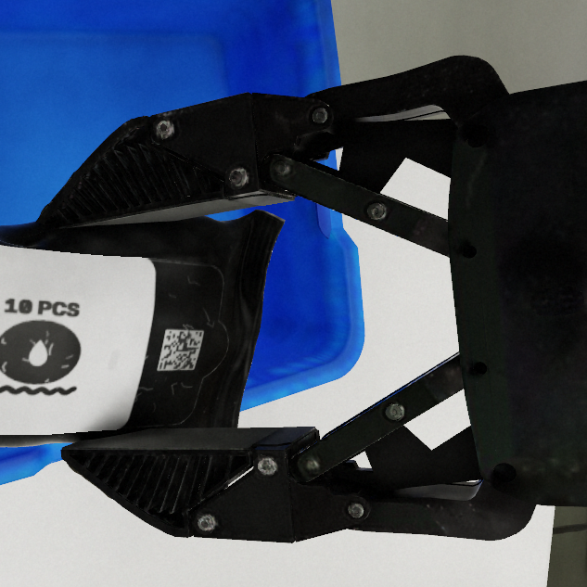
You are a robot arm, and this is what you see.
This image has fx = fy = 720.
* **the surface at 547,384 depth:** 143 mm.
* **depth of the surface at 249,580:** 482 mm.
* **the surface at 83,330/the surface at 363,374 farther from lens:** The surface at 363,374.
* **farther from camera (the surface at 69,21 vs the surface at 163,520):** The surface at 69,21.
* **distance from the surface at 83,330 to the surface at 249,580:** 349 mm.
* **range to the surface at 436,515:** 169 mm.
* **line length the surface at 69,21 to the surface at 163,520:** 296 mm.
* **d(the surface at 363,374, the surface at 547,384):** 395 mm.
